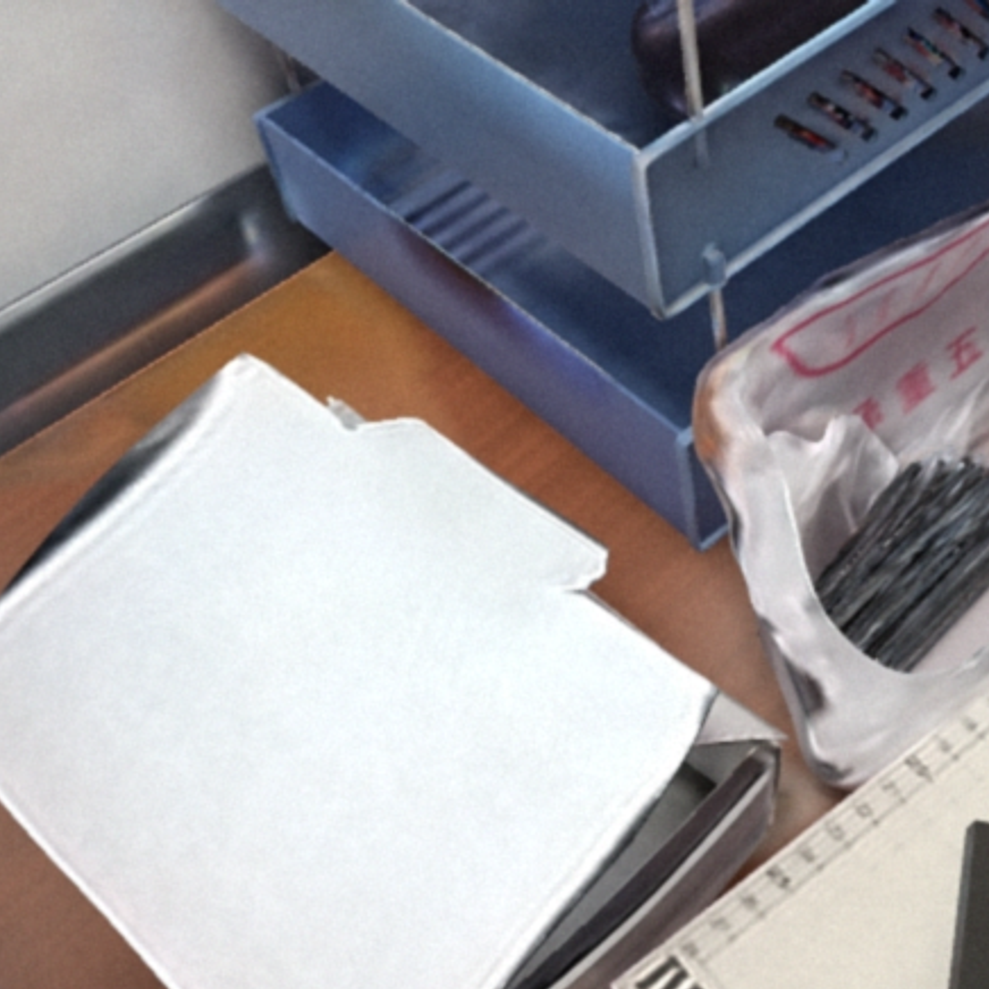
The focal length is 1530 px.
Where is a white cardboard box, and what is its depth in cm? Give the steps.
Location: (463, 779)
Edge pixels: (140, 956), (587, 531)
Apparent size = √((587 - 140)² + (956 - 531)²) = 617 px
Physical size ≈ 16.0 cm
Depth = focal length × physical size / apparent size = 1530 × 16.0 / 617 = 39.7 cm
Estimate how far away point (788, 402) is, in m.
0.492
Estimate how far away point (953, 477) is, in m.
0.531
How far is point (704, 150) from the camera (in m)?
0.409
